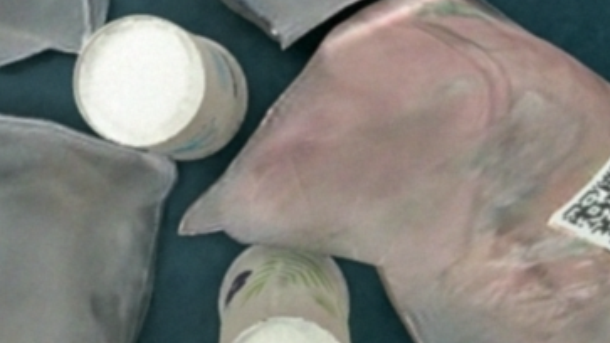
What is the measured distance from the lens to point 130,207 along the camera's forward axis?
0.226 m

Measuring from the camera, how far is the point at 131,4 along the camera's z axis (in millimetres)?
232

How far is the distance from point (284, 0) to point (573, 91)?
5.55 inches

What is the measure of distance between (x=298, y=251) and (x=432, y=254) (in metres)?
0.069

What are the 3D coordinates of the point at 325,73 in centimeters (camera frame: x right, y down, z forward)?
(0.9, -5.3, 21.3)

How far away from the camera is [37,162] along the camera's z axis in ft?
0.703

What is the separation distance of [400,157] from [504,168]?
4.7 cm

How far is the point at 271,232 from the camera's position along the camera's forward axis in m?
0.232

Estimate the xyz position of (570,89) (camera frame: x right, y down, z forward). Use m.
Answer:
(0.120, -0.040, 0.197)

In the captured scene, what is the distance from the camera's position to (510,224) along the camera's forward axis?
215 millimetres

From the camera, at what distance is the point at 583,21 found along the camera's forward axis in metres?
0.250

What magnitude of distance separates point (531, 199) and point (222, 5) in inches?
7.53

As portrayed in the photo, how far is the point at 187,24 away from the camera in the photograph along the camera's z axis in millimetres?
235

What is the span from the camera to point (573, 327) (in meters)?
0.226

